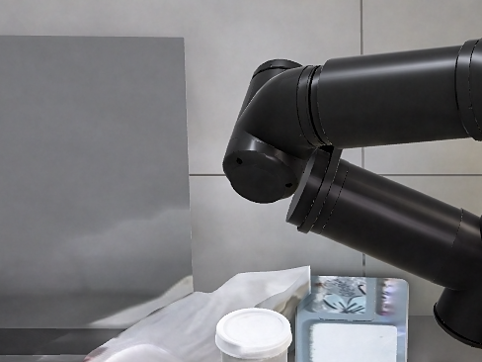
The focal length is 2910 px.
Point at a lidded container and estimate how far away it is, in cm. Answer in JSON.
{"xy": [353, 316], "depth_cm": 331.8}
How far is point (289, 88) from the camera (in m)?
2.691
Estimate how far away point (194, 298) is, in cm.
329.7
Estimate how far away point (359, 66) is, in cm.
266.2
